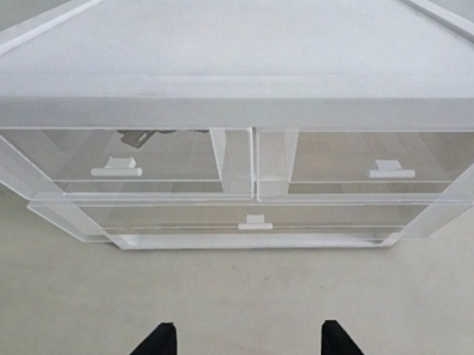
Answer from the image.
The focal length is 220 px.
Q1. I want to know how far the white drawer cabinet at (x=354, y=96) is from the camera. [centimetres] Answer in a sentence.
A1. The white drawer cabinet at (x=354, y=96) lies at roughly 10.2 cm from the camera.

Q2. how far pixel (x=458, y=268) from gripper fingers
[centimetres] Answer in a sentence.
A2. The distance separating pixel (x=458, y=268) from the fingertips is 32.7 cm.

Q3. In the picture from the camera on the wrist, what's the up/down difference between the white drawer cabinet at (x=354, y=96) and the gripper's direction line, in centimetres? Answer in a sentence.
A3. Looking through the wrist camera, the vertical separation between the gripper's forward line and the white drawer cabinet at (x=354, y=96) is 9.0 cm up.

Q4. how much sideways and how much vertical for the gripper to target pixel (x=90, y=52)
[centimetres] Answer in a sentence.
A4. The in-plane displacement between the gripper axis and pixel (x=90, y=52) amounts to 10.2 cm left and 12.5 cm up.

Q5. How far ahead along the tool axis is pixel (x=90, y=52) from the TCP, in centimetres? Answer in a sentence.
A5. The remaining forward travel before the fingers are even with pixel (x=90, y=52) is 7.0 cm.

Q6. From the jaws, how far left or right is the white drawer cabinet at (x=354, y=96), in centimetres? Answer in a sentence.
A6. Relative to the jaws, the side-to-side position of the white drawer cabinet at (x=354, y=96) is 4.7 cm right.

